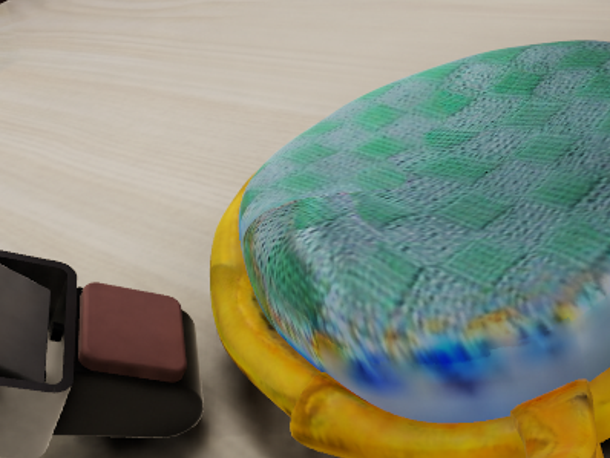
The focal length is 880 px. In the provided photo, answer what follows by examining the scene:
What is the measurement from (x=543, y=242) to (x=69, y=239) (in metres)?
0.164

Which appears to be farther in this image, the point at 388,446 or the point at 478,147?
the point at 478,147

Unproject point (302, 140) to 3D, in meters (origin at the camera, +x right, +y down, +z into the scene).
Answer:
(-0.001, -0.021, 0.205)

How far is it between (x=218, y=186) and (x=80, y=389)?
0.366ft

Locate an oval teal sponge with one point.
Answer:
[420, 256]

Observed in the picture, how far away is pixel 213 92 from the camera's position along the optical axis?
13.06 inches

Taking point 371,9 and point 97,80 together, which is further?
point 97,80

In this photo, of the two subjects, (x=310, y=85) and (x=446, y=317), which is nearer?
(x=446, y=317)

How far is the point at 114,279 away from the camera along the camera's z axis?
0.239 m

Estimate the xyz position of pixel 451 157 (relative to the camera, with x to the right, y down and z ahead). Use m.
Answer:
(0.030, -0.015, 0.180)

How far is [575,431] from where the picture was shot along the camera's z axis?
12.8 centimetres

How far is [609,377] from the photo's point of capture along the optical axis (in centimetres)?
13.6

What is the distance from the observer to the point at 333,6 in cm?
37.2

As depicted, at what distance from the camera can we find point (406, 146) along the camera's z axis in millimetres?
189

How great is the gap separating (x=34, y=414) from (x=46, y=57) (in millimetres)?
317

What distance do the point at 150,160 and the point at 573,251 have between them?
0.608 ft

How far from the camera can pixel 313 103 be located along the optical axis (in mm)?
295

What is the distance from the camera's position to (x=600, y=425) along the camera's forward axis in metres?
0.133
